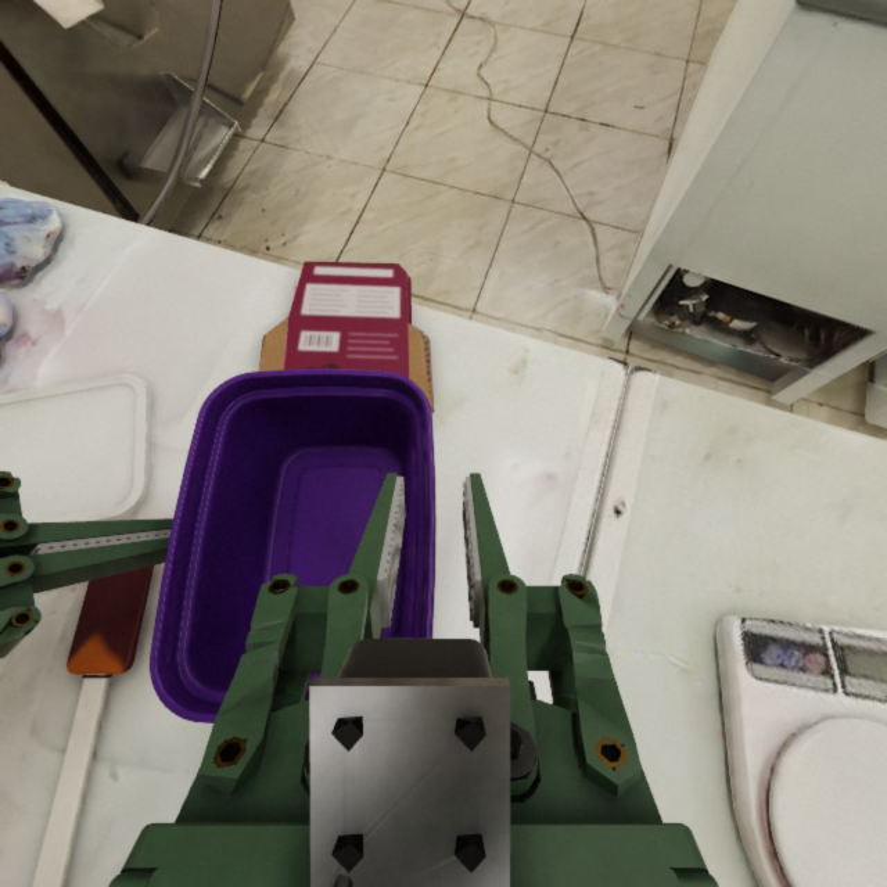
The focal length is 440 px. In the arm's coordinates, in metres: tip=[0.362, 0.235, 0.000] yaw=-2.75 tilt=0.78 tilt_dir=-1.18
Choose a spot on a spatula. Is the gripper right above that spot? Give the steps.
Spatula: pixel (104, 627)
Spot straight below the gripper: (434, 504)
Error right in the picture ≈ -0.241 m
Error up in the picture ≈ -0.060 m
Picture right, in the arm's axes = (cos(yaw), sin(yaw)) = (cos(-2.75), sin(-2.75)) = (-0.924, -0.382)
Picture up, in the arm's axes = (-sin(yaw), cos(yaw)) = (0.382, -0.924)
Move = error right × picture right + error up × picture up = -0.241 × (-0.924, -0.382) + (-0.060) × (0.382, -0.924) = (0.200, 0.148) m
Goal = tip + move = (0.362, 0.235) + (0.200, 0.148) = (0.562, 0.383) m
Length of the move = √(0.200² + 0.148²) = 0.249 m
Lined up (within 0.02 m)? 0.249 ≥ 0.02, so no
